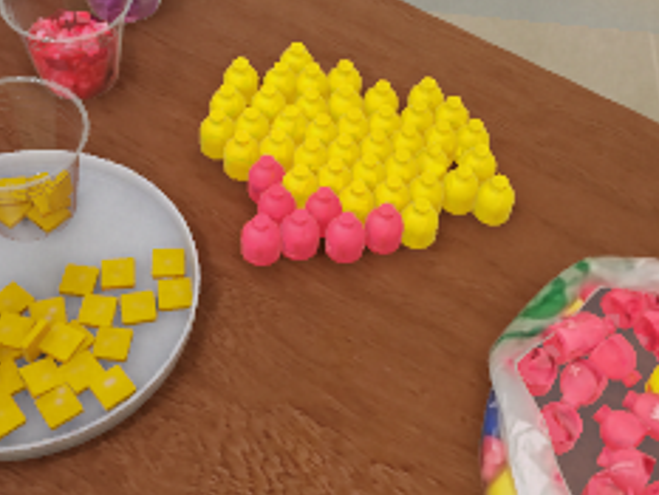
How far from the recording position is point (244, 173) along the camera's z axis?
0.758m

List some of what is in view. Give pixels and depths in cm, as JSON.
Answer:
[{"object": "white plate", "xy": [114, 199], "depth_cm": 73.6}]

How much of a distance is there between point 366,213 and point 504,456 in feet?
0.663

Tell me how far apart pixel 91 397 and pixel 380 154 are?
0.273 meters

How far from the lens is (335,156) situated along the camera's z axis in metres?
0.751

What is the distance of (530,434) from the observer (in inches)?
24.00

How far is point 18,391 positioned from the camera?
643 mm

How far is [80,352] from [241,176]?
184 millimetres

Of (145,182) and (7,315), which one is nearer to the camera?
(7,315)

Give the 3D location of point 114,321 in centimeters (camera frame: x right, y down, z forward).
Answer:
(-14.3, 4.8, 67.9)

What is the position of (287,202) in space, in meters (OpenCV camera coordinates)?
(-0.030, -0.033, 0.721)

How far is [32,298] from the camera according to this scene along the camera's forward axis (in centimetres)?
67.8

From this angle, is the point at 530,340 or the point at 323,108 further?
the point at 323,108

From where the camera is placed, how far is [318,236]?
719 millimetres

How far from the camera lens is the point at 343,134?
0.749 meters

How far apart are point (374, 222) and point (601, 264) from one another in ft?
0.526

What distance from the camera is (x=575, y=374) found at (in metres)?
0.661

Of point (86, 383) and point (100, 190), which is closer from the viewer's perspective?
point (86, 383)
